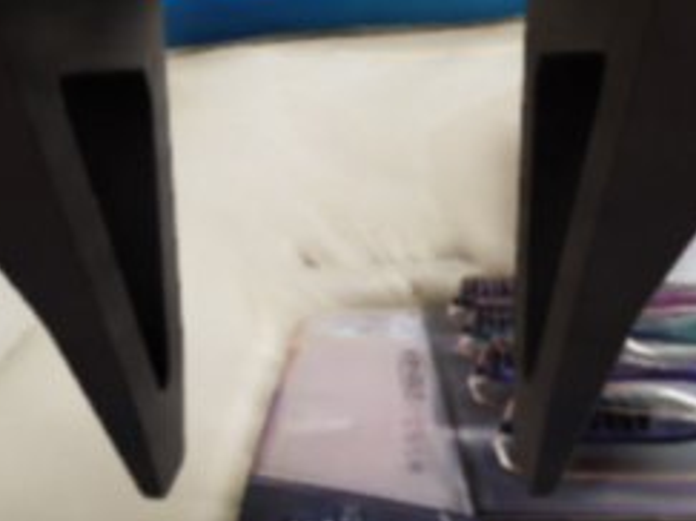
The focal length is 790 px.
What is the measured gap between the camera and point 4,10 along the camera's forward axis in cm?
7.6

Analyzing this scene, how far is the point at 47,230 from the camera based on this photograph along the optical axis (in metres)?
0.085

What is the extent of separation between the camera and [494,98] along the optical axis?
308 millimetres

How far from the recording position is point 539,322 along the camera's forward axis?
116mm

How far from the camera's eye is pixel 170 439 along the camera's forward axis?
0.116 m

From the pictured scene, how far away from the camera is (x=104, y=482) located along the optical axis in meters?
0.138

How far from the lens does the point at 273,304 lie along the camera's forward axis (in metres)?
0.250

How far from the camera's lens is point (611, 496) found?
0.440 ft

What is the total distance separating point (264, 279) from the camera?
255 mm
